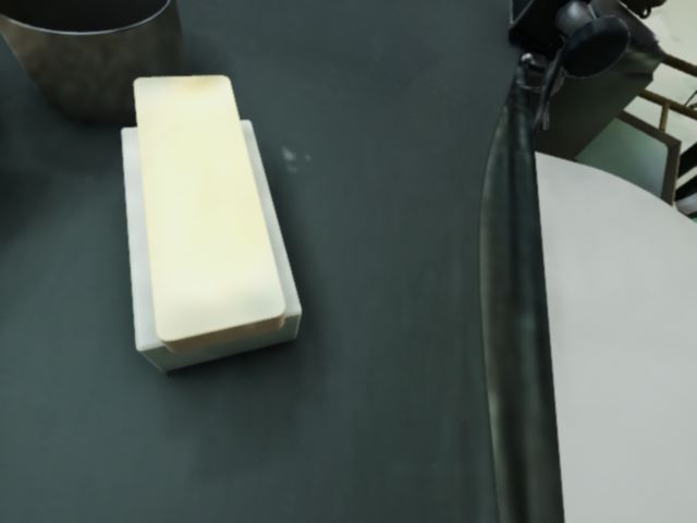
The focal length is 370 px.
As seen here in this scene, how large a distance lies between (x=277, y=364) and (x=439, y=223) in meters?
0.079

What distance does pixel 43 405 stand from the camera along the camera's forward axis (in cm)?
9.1

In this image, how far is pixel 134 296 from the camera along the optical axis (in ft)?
0.278

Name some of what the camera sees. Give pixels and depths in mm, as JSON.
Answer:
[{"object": "cream rectangular slab", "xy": [206, 205], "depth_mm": 87}]

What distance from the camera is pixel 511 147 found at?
0.569ft

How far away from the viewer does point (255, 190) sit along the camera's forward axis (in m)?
0.092

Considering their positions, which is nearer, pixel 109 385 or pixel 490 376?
pixel 109 385

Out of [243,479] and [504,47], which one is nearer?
[243,479]

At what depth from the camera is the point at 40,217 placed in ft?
0.373

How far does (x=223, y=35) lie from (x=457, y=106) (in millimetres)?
114

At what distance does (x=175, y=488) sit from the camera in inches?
3.48

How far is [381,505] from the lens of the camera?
95 mm

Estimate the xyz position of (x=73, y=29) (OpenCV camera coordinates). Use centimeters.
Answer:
(-11.1, -9.3, 14.9)

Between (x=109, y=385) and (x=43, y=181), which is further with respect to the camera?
(x=43, y=181)

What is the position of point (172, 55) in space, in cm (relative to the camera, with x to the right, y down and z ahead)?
(-6.3, -7.3, 13.2)

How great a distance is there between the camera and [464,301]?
0.127 m

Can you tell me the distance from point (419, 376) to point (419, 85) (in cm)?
14.0

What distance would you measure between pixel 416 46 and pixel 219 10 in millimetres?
100
